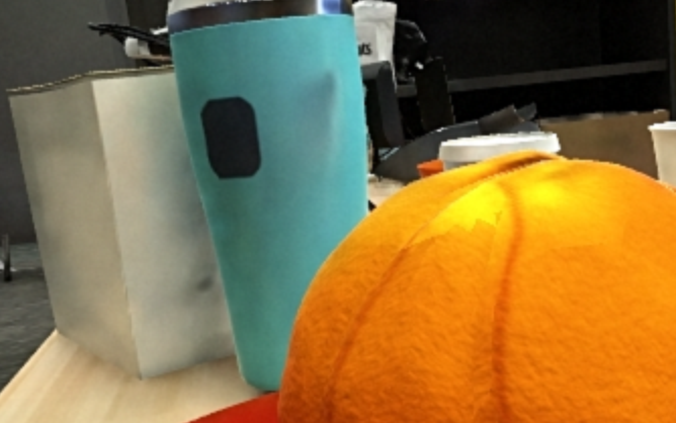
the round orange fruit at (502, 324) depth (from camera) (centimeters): 19
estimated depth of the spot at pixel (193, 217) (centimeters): 47
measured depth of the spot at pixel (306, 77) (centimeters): 38
